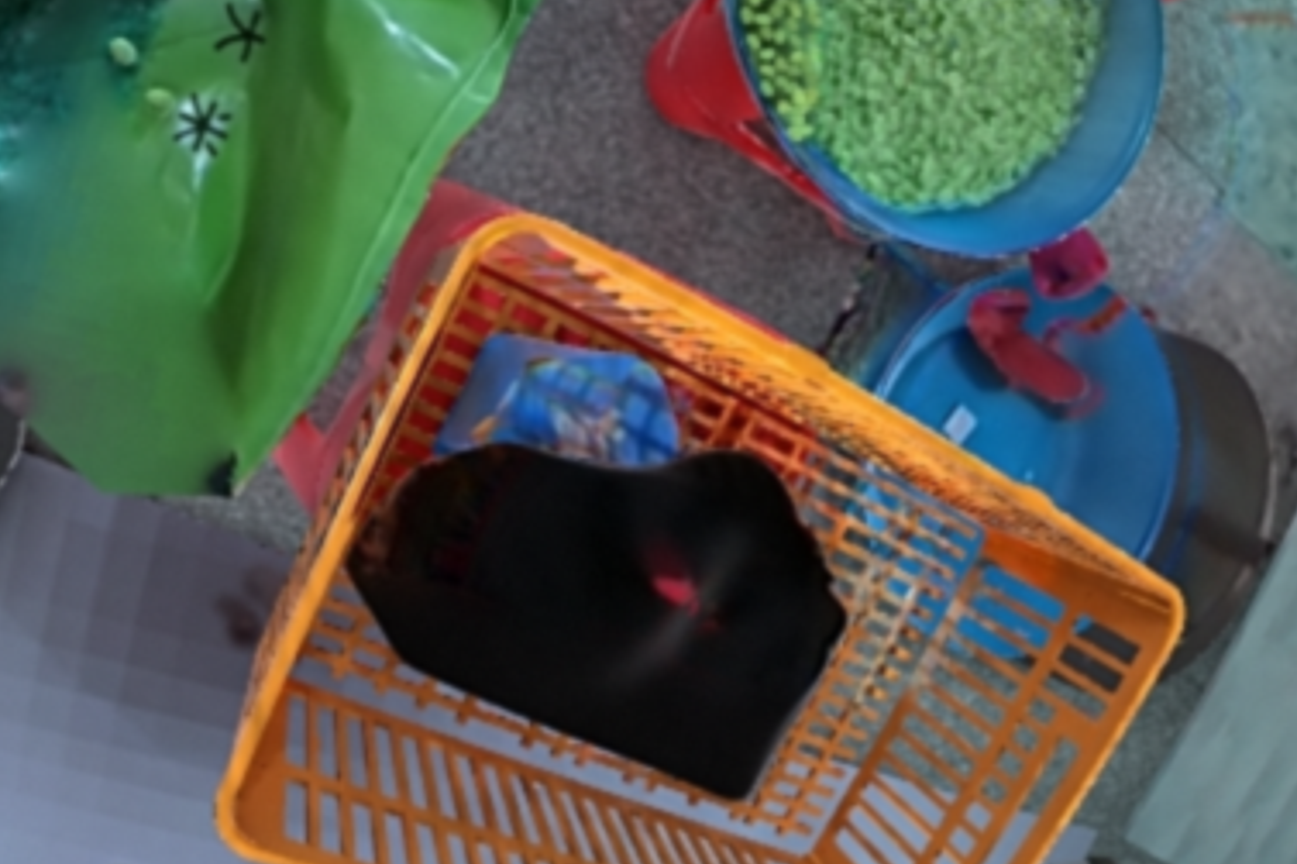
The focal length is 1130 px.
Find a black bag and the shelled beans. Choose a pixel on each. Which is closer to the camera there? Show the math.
Black bag: at (596, 600), depth ≈ 60.7 cm
Shelled beans: at (971, 60), depth ≈ 83.3 cm
Comparison: 60.7 < 83.3
Answer: black bag
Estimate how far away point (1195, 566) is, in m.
1.422
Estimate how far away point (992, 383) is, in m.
1.263
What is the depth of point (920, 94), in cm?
84.0
